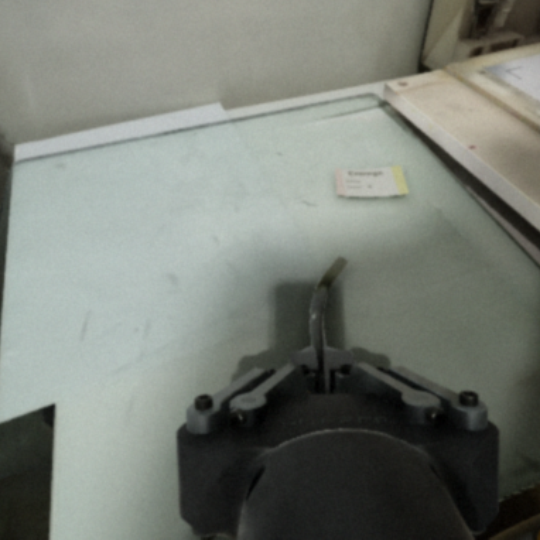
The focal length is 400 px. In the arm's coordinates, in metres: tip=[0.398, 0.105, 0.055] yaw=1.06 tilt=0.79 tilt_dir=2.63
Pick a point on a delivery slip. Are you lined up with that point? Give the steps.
Delivery slip: at (361, 185)
Spot straight below the gripper: (317, 356)
Error right in the image ~ 0.044 m
Error up in the image ~ 0.157 m
Image right, in the arm's axes = (cos(yaw), sin(yaw)) = (cos(1.06), sin(1.06)) = (0.489, 0.872)
Image up, in the arm's axes = (-sin(yaw), cos(yaw)) = (-0.872, 0.489)
Move = error right * image right + error up * image up = 0.044 * (0.489, 0.872) + 0.157 * (-0.872, 0.489) = (-0.115, 0.115) m
Goal = tip + move = (0.398, 0.105) + (-0.115, 0.115) = (0.283, 0.220) m
Length of the move = sqrt((-0.115)**2 + 0.115**2) = 0.163 m
Lined up (within 0.02 m)? 0.163 >= 0.02, so no
